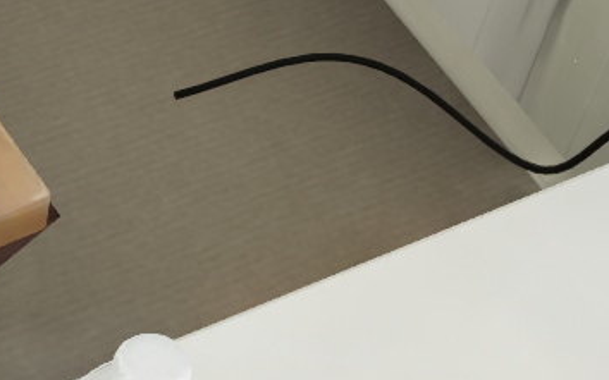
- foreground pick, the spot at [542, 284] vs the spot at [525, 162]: The spot at [542, 284]
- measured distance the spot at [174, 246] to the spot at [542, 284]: 0.96 metres
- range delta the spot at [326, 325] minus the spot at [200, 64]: -1.14 metres
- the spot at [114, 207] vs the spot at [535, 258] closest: The spot at [535, 258]
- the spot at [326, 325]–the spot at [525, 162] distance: 1.07 metres
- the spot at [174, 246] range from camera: 1.95 metres
